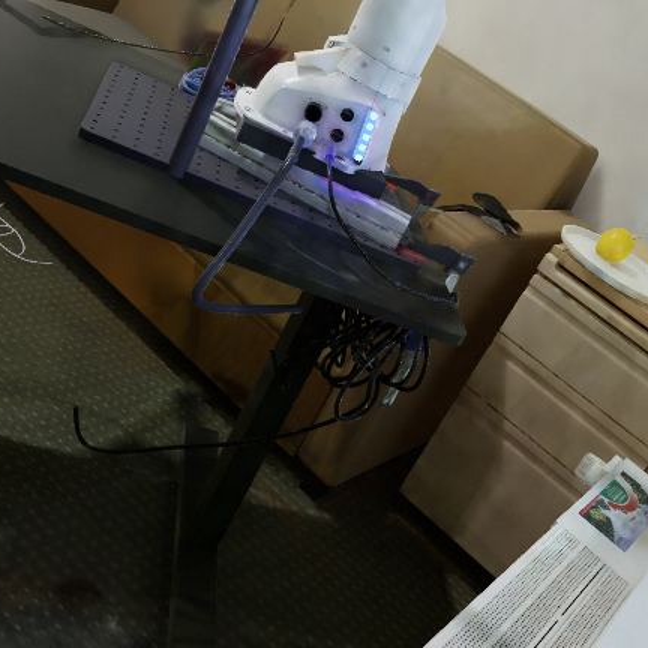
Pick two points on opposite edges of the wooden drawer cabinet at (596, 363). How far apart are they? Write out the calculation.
Physical size: about 13.9 cm
Endpoints: (577, 389), (619, 333)
Size in pixels = sqrt((619 - 577)^2 + (389 - 333)^2) = 70 px
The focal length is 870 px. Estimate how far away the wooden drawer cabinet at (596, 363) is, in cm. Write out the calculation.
Depth = focal length * physical size / size in pixels = 870 * 13.9 / 70 = 172.8 cm
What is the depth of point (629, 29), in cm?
227.5
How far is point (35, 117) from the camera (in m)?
0.986
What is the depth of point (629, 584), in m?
1.041
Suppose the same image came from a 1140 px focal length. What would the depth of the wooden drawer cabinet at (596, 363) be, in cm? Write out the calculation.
Depth = focal length * physical size / size in pixels = 1140 * 13.9 / 70 = 226.4 cm
